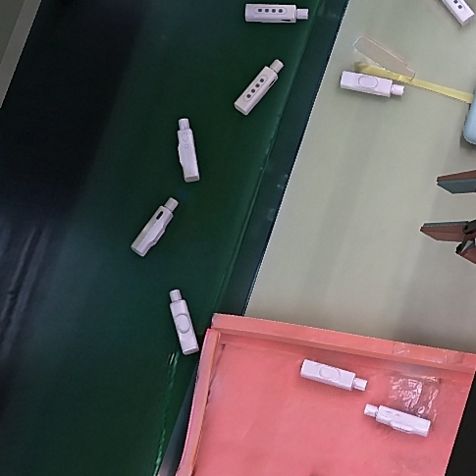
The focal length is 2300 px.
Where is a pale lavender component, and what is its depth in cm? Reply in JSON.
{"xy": [367, 84], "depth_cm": 204.5}
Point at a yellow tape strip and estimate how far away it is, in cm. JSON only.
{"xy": [449, 91], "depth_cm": 205.3}
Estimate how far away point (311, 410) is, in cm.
195.2
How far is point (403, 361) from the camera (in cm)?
195.9
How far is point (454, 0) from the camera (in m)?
2.068
